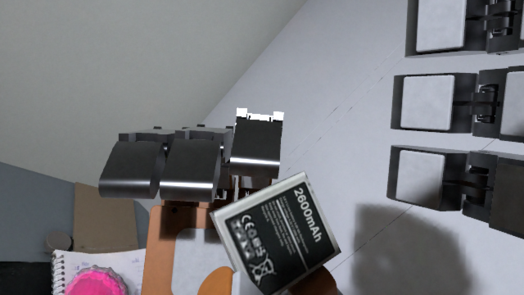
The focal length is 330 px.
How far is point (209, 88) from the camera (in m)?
1.215
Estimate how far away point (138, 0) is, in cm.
94.7
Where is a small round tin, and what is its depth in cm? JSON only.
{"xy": [55, 243], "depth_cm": 49.1}
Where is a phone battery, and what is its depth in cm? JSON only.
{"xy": [286, 214], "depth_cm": 18.6}
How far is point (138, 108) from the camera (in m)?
1.163
